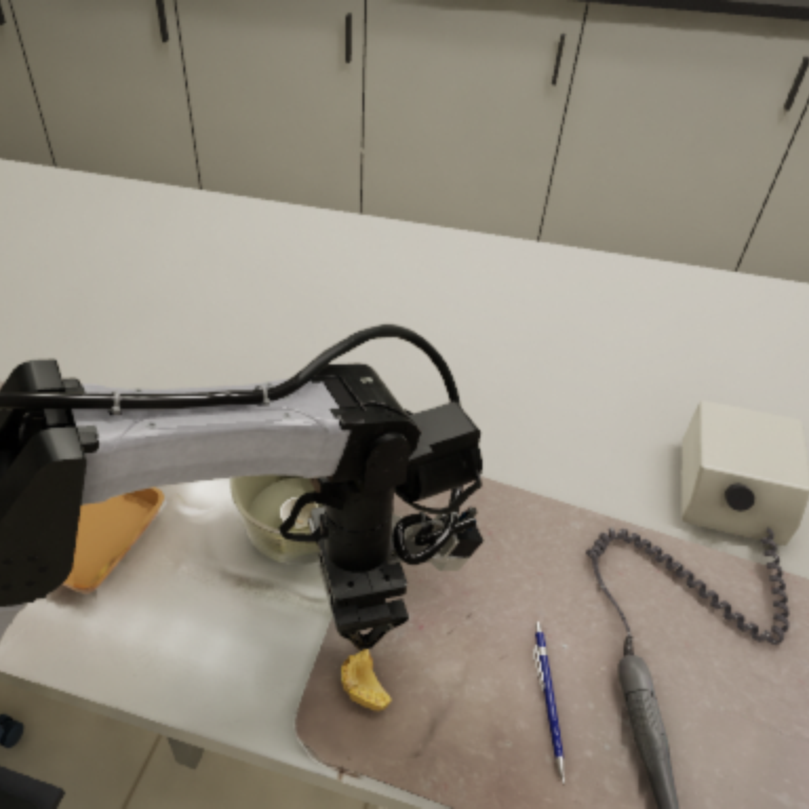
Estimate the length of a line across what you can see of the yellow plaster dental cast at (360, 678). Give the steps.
Actual span ~ 5.6 cm
Endpoints: (350, 655), (374, 709)
Span in the image = sqrt((374 - 350)**2 + (709 - 655)**2) = 59 px
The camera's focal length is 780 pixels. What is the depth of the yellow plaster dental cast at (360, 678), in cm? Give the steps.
Distance from the camera = focal length * actual span / span in the image = 780 * 5.6 / 59 = 74.0 cm
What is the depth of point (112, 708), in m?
0.760
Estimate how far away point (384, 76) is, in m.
2.322
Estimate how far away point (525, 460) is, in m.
0.978
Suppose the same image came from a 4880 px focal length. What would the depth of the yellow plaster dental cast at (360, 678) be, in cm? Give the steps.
Distance from the camera = focal length * actual span / span in the image = 4880 * 5.6 / 59 = 463.2 cm
